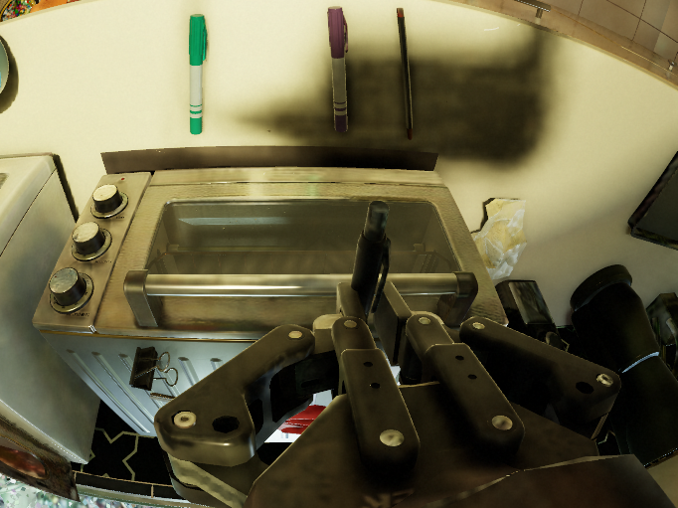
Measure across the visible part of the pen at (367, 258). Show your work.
Physical span ≈ 1.3 cm
Edges: (355, 256), (390, 262)
Span in the image = √((390 - 355)² + (262 - 256)²) = 36 px
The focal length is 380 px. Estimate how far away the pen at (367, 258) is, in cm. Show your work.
Depth = focal length · physical span / span in the image = 380 · 1.3 / 36 = 13.7 cm
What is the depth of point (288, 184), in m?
0.415
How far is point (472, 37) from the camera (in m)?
0.340
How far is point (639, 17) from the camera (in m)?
0.917
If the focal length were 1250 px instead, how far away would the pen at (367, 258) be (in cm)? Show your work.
Depth = focal length · physical span / span in the image = 1250 · 1.3 / 36 = 45.1 cm
